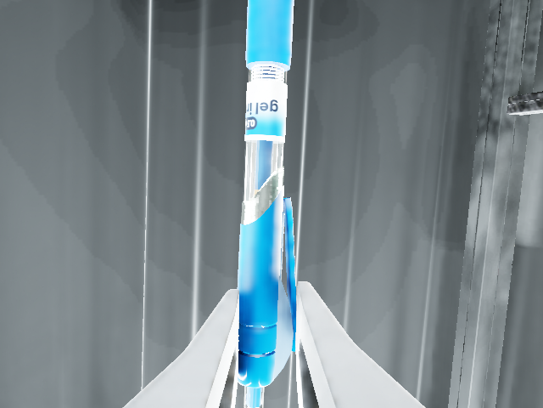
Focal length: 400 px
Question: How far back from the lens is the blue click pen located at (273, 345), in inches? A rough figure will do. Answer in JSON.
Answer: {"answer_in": 4}

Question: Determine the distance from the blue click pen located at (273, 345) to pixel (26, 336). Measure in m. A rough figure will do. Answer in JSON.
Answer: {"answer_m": 1.27}

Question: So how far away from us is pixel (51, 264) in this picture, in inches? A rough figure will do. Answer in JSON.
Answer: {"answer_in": 44}

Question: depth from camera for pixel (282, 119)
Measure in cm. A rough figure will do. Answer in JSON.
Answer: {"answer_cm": 10}

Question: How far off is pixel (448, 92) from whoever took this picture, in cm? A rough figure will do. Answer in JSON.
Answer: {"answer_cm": 108}

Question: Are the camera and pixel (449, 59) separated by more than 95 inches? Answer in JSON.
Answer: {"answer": false}

